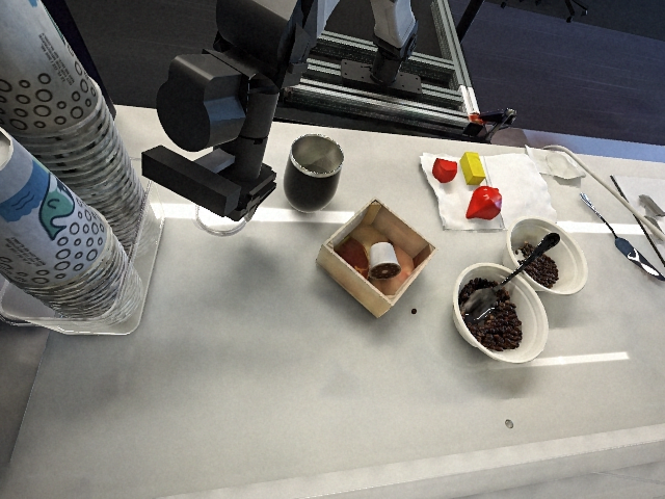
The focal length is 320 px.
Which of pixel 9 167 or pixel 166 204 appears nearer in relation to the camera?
pixel 9 167

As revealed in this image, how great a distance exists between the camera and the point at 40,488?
333 mm

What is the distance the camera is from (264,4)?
269 mm

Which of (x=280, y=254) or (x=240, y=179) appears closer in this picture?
(x=240, y=179)

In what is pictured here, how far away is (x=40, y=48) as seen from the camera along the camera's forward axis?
0.230 metres

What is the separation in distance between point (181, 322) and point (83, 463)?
17.0cm

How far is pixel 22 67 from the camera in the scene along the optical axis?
228mm

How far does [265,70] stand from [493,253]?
0.501 meters

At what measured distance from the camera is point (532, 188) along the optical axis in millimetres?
680

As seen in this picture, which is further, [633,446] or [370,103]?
[370,103]

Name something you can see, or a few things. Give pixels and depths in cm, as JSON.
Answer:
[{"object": "black tumbler", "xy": [316, 158], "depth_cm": 53.6}, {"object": "white power cable", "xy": [569, 153], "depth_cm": 74.4}, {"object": "red faceted toy", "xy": [481, 200], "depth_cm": 60.2}, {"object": "white bowl", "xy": [534, 342], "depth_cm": 48.3}, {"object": "wooden box", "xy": [405, 240], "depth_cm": 53.7}]

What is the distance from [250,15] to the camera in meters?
0.271

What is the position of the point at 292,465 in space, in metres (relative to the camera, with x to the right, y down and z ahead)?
(-0.048, 0.258, 0.388)

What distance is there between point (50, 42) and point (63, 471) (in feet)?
1.338

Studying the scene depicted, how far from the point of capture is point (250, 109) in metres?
0.321

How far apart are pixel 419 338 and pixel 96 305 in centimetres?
41.9

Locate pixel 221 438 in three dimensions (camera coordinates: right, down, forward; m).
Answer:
(-0.132, 0.224, 0.385)

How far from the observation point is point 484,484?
325mm
